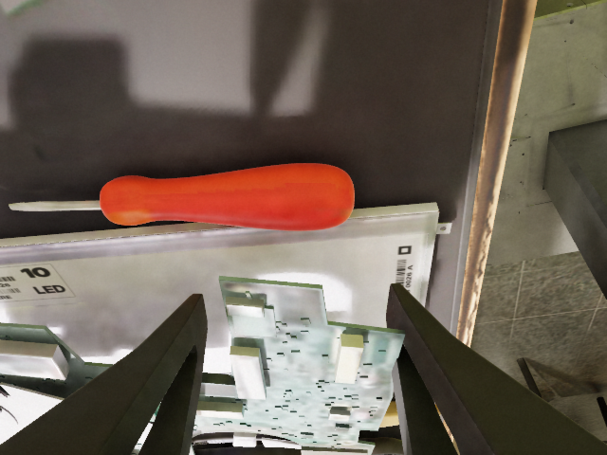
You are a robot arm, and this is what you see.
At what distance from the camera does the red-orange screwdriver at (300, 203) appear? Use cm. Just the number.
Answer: 14.4
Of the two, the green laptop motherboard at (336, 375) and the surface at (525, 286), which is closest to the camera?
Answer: green laptop motherboard at (336, 375)
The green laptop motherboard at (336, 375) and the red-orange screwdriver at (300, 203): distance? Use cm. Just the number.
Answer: 5.1
